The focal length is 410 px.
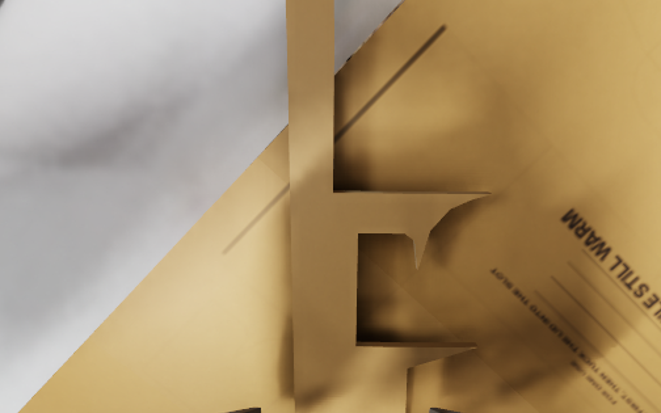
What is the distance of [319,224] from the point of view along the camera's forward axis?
129 millimetres

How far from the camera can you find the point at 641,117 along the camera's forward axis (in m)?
0.126

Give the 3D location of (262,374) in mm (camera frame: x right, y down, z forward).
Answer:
(-24, 61, 153)

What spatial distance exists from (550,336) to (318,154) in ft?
0.343

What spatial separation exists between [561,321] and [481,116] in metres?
0.079

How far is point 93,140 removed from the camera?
17.0cm

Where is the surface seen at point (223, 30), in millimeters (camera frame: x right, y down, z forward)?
(-40, -67, 157)

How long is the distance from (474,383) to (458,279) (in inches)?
1.64

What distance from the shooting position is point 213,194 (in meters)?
0.174

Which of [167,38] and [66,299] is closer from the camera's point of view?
[167,38]

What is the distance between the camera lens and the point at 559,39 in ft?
0.395

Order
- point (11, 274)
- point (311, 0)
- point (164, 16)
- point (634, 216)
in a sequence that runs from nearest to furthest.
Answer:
point (311, 0)
point (634, 216)
point (164, 16)
point (11, 274)

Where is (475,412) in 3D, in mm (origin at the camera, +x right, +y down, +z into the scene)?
(54, 76, 154)

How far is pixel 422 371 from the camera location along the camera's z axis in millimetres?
151

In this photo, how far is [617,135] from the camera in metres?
0.128

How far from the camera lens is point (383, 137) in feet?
0.421

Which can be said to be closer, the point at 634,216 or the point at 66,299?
the point at 634,216

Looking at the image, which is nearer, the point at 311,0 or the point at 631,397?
the point at 311,0

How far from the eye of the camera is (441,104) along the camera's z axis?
12.5 cm

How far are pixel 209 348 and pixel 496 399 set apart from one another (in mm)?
106

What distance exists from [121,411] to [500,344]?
0.142 m

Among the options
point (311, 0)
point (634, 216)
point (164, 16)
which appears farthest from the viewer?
point (164, 16)

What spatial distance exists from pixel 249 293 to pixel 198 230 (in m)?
0.028
